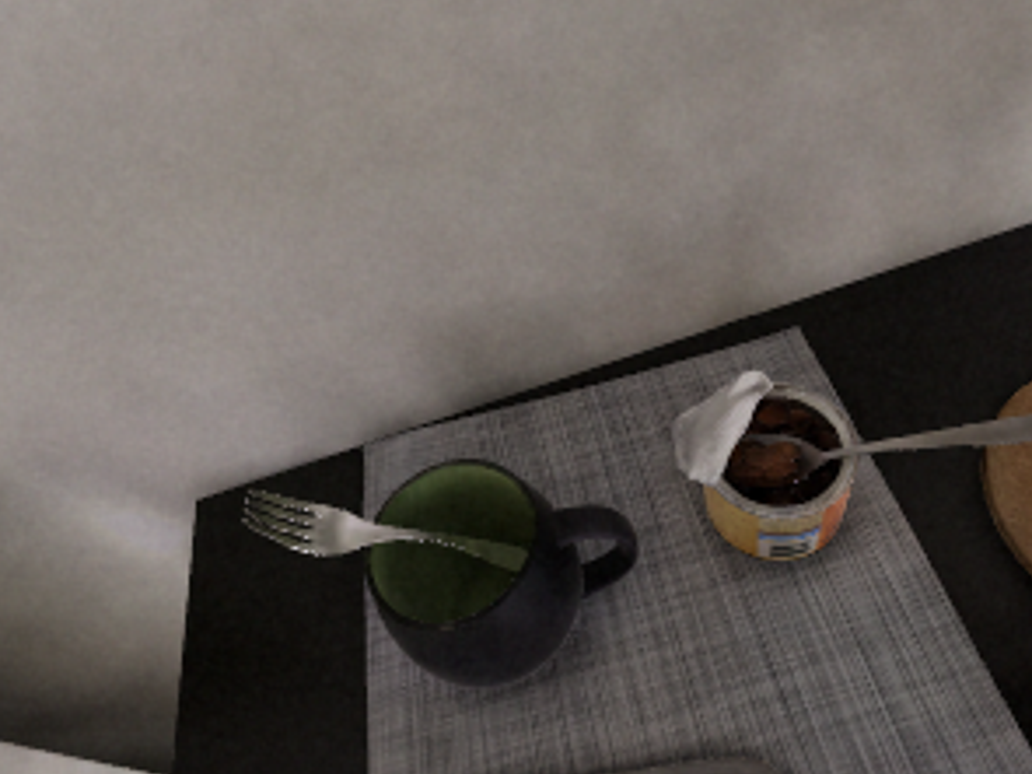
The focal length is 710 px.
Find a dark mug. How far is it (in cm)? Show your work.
Location: (533, 614)
Edge pixels: (404, 483), (570, 634)
Apparent span = √((570 - 404)² + (634 - 483)²) = 224 px
True span ≈ 11.5 cm
Distance = focal length × true span / apparent span = 710 × 11.5 / 224 = 36.5 cm
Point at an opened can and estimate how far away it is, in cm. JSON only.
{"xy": [767, 530], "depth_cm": 38.3}
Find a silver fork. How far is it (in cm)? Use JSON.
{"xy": [341, 537], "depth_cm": 33.9}
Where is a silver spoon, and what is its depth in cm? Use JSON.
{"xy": [1002, 432], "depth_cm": 33.2}
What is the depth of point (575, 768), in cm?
37.0
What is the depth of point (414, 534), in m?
0.356
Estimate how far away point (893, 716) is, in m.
0.359
